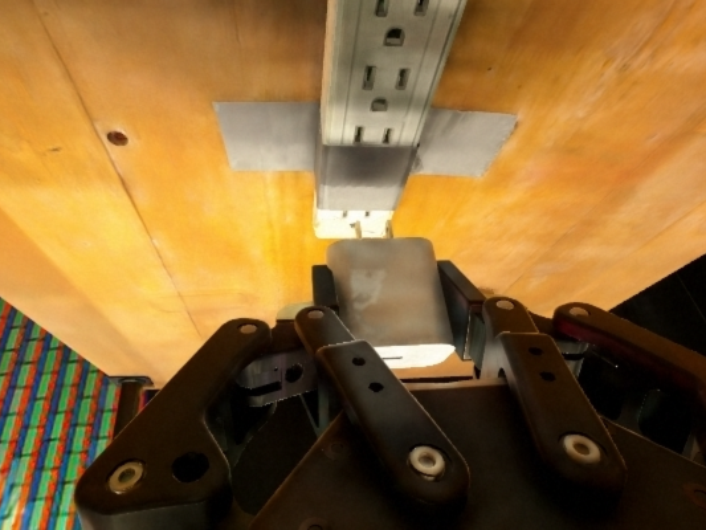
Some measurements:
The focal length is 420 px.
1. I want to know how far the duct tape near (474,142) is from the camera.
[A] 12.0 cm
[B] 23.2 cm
B
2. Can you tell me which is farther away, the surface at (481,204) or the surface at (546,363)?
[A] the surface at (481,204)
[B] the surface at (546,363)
A
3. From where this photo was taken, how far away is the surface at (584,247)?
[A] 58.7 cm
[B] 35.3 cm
B
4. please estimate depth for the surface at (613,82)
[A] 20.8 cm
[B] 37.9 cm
A
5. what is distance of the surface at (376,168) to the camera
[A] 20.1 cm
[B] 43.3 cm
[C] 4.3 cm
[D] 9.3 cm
A
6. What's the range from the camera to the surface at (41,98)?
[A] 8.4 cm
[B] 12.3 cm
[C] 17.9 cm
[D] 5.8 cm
C
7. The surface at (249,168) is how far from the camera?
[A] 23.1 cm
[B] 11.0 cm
A
